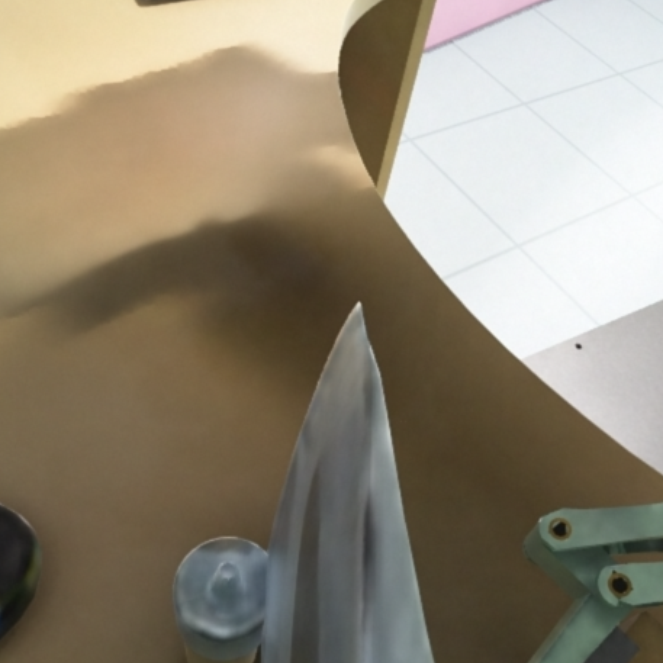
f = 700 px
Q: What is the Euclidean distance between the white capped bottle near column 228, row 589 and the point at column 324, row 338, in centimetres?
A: 17.5
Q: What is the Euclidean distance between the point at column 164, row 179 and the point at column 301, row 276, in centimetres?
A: 10.2
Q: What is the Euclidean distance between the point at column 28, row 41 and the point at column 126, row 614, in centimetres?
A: 37.7
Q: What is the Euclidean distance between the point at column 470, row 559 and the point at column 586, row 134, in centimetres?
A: 180.4
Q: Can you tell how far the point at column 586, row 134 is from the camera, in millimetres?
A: 1866
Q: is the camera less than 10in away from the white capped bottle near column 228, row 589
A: yes
